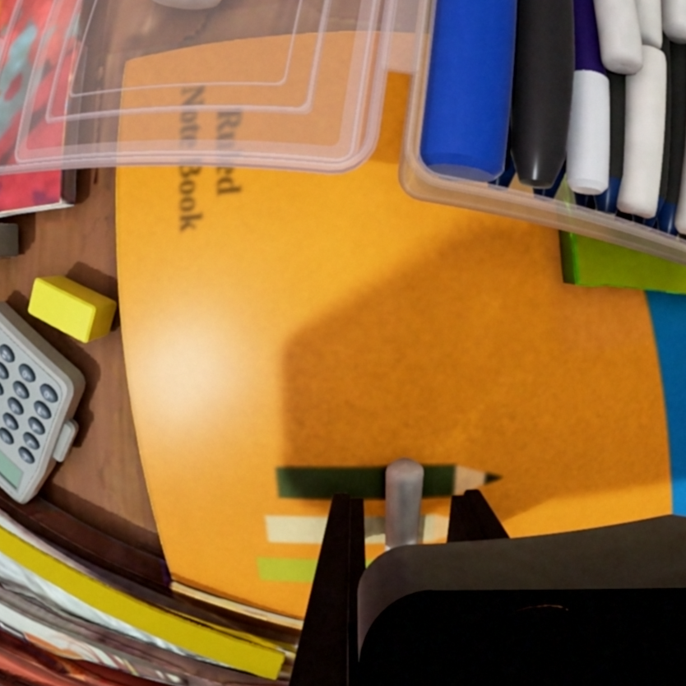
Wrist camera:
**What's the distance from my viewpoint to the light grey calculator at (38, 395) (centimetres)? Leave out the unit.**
10.4

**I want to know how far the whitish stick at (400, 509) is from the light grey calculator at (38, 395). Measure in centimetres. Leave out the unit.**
10.5

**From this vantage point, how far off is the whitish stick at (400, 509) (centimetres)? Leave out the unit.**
10.0

